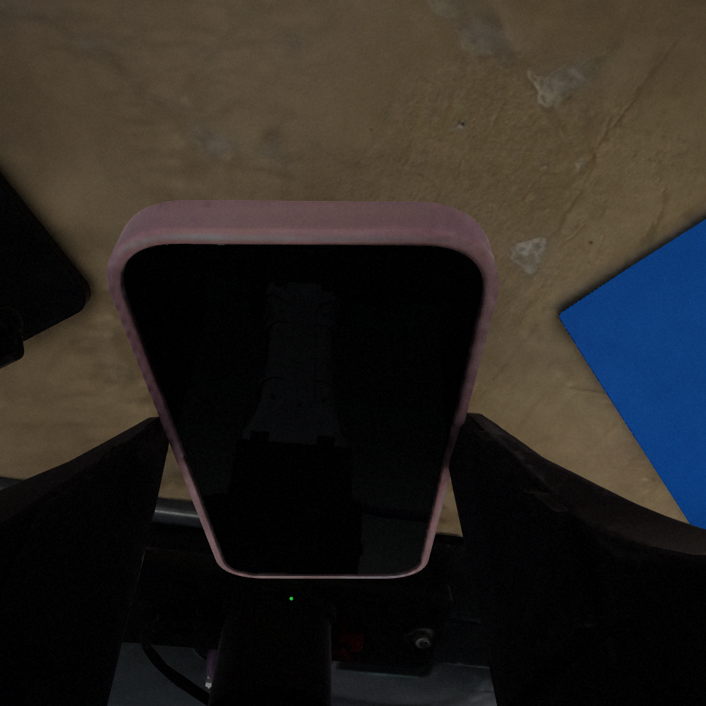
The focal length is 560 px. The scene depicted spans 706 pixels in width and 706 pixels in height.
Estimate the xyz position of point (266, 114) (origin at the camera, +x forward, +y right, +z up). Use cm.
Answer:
(22.6, -3.4, 9.5)

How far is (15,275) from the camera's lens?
246mm

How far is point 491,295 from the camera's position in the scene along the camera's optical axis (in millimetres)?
108

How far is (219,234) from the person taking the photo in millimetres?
98

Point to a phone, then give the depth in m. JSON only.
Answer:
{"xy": [348, 422], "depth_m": 0.138}

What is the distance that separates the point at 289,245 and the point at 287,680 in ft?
0.788

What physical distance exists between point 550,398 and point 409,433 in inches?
7.07

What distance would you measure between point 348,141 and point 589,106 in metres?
0.098

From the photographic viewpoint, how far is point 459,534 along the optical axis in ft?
1.122

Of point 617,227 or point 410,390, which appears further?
point 617,227

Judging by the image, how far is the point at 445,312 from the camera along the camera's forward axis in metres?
0.112

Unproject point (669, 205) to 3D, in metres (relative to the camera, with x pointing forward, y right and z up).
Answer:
(0.249, 0.140, 0.065)

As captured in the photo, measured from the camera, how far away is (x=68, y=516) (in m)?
0.099

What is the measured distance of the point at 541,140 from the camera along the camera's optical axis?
0.235 m

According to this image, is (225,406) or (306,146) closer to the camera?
(225,406)

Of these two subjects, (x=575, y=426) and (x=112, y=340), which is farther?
(x=575, y=426)

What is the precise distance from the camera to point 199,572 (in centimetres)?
30.6

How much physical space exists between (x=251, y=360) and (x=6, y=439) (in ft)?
0.797
